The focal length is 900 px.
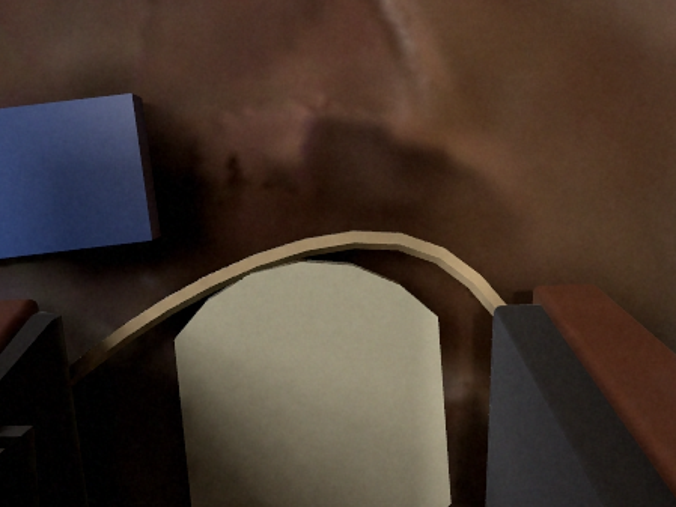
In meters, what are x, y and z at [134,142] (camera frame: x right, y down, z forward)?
(-0.014, -0.008, 0.061)

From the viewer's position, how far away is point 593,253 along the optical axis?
0.222 ft

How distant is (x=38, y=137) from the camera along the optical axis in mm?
61

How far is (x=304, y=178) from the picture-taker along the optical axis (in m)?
0.066

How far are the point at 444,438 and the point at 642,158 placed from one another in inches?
1.00

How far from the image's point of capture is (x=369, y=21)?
0.065 m

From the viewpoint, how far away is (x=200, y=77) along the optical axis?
0.065 meters

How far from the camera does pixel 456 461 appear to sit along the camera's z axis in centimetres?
6.9

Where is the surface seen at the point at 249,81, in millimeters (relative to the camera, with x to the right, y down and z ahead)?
(-6, -12, 65)

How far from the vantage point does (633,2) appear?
66 mm

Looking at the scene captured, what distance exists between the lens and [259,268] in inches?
2.55

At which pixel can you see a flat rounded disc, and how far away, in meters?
(268, 485), 0.065 meters

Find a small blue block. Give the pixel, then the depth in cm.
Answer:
[56, 184], 6.1 cm

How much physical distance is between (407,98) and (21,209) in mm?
28
